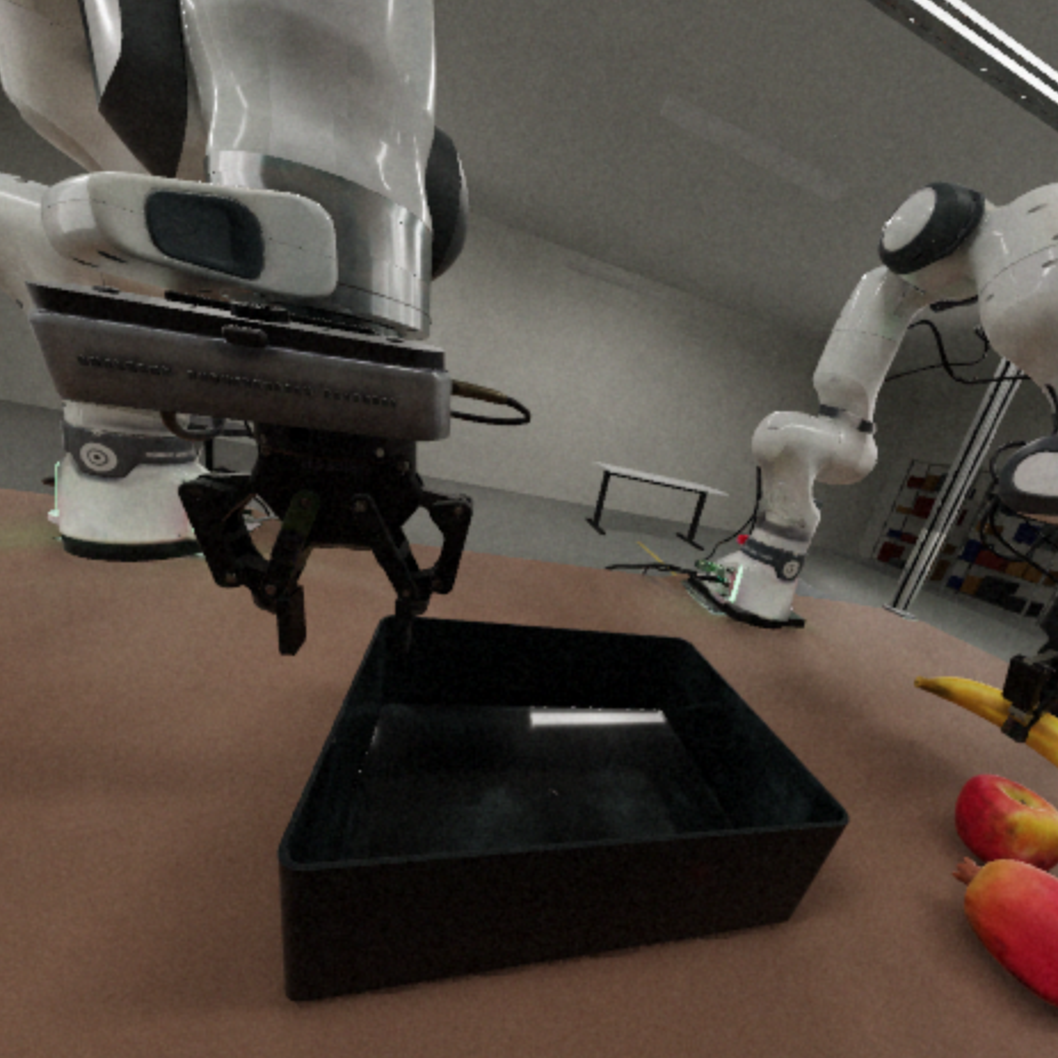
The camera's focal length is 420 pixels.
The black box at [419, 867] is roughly 33 centimeters across.
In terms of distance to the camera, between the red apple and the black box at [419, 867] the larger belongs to the red apple.
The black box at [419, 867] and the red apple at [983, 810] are 49 centimeters apart.
